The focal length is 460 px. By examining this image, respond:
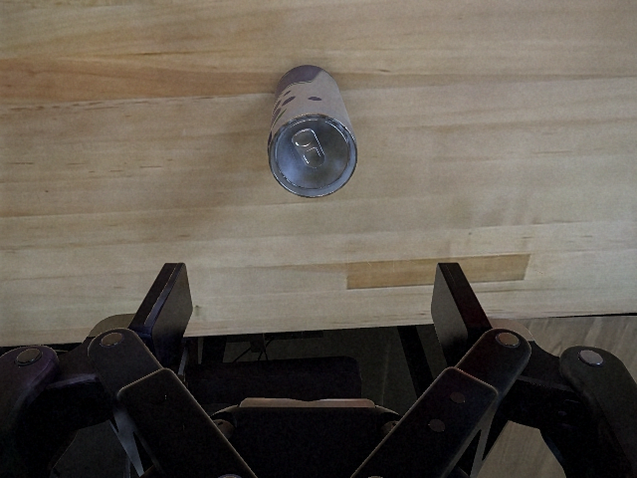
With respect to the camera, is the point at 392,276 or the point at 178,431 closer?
the point at 178,431

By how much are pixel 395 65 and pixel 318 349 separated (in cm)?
127.3

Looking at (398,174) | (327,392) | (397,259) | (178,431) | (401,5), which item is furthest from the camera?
(327,392)

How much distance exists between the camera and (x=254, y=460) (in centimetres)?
8.9

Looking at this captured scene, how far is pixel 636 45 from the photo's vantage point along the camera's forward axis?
36.5 cm

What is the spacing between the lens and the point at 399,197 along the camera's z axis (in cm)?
42.6

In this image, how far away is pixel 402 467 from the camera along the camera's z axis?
3.16 inches

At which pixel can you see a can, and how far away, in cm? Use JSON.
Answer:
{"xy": [309, 144], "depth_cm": 25.6}

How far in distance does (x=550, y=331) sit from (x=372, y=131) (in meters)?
0.337

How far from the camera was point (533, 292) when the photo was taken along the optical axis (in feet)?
1.615

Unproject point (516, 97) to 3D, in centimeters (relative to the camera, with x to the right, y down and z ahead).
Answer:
(16.5, -11.9, 38.2)

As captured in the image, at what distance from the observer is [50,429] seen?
115mm

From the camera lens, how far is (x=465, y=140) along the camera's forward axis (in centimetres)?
40.0

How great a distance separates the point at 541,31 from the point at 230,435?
0.382m

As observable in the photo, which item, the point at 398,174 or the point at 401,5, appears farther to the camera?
the point at 398,174

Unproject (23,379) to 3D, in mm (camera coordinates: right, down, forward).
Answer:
(-67, 32, 104)

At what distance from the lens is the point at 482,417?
0.092 meters

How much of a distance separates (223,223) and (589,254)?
1.220 ft
